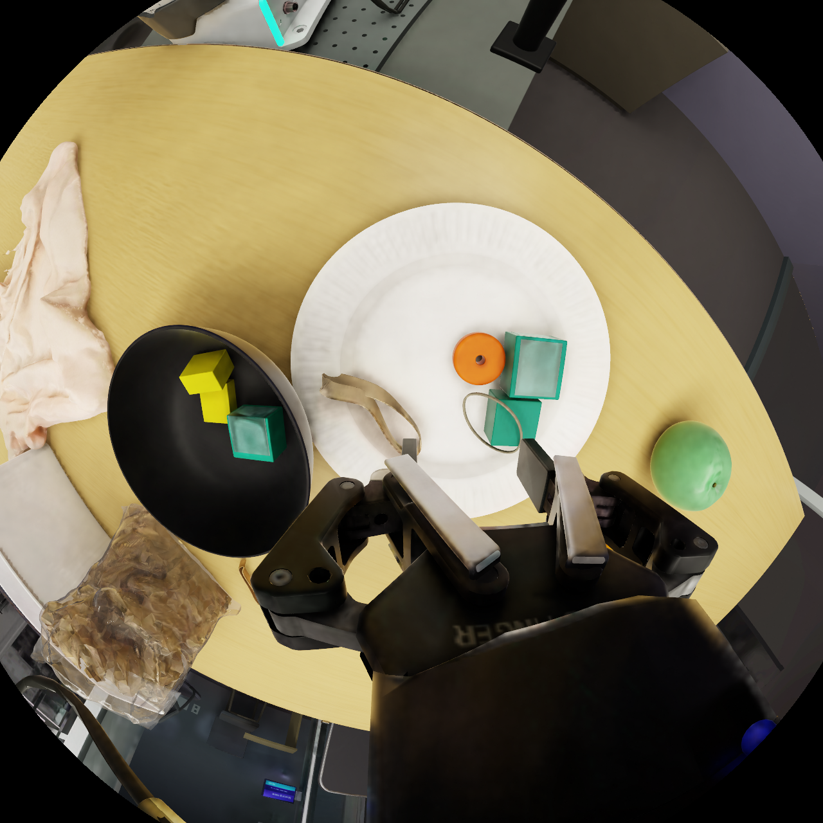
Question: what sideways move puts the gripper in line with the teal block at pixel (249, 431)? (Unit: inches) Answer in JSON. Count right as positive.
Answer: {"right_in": -5.5}

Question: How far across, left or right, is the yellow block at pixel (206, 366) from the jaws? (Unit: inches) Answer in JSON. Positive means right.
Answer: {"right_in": -6.7}

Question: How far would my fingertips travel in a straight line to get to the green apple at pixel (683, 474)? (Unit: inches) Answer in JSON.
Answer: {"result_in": 7.6}

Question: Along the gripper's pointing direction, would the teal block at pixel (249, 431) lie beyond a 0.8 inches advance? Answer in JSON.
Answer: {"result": true}

